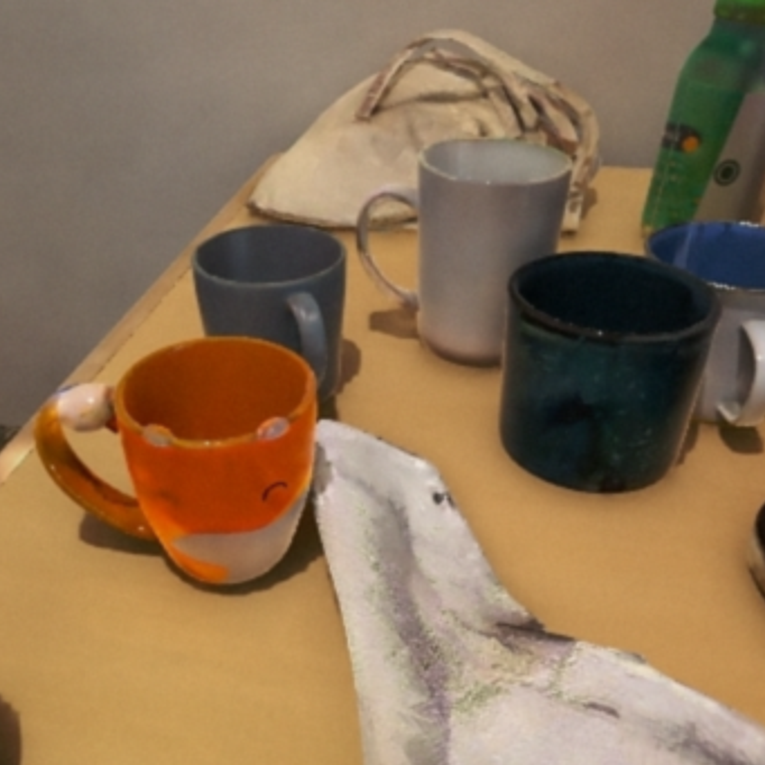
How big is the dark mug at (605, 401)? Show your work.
True span ≈ 13.3 cm
Endpoints: (598, 493), (618, 253)
Span in the image = sqrt((618 - 598)^2 + (493 - 253)^2) = 241 px
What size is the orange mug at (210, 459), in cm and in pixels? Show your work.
True span ≈ 12.0 cm
Endpoints: (40, 459), (313, 459)
Span in the image = 313 - 40 = 273 px
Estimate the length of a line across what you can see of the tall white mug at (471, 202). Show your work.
True span ≈ 12.6 cm
Endpoints: (417, 315), (504, 136)
Span in the image = sqrt((504 - 417)^2 + (315 - 136)^2) = 199 px
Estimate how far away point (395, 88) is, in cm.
73.5
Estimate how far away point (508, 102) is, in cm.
71.8
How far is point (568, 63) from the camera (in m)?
0.815
